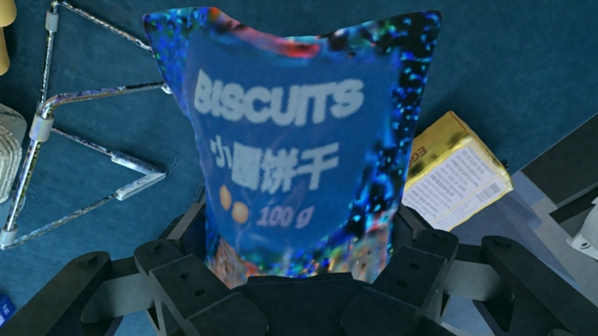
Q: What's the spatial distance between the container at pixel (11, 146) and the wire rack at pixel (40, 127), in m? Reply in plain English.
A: Looks like 0.187 m.
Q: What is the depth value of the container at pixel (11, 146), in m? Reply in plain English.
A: Estimated at 0.291 m.
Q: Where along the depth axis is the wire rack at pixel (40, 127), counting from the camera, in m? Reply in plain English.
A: Approximately 0.165 m.
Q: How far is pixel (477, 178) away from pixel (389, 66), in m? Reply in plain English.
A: ~0.260 m
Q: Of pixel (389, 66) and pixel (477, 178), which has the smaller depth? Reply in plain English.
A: The nearer one is pixel (389, 66).
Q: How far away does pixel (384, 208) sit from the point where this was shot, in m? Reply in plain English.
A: Approximately 0.121 m.
